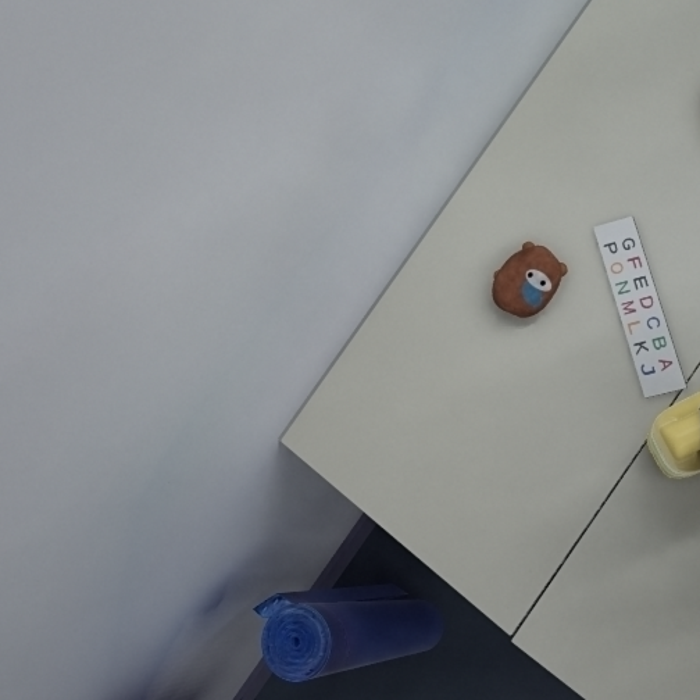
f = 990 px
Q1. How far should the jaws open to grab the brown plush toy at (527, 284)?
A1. The brown plush toy at (527, 284): about 0.3 ft.

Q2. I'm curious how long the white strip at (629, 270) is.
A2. My estimate is 0.8 ft.

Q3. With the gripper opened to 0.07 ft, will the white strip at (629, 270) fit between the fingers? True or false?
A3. false

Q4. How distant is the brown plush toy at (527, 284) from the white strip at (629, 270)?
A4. Estimated: 0.4 ft.

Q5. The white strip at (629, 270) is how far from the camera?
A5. I'd estimate 4.2 ft.

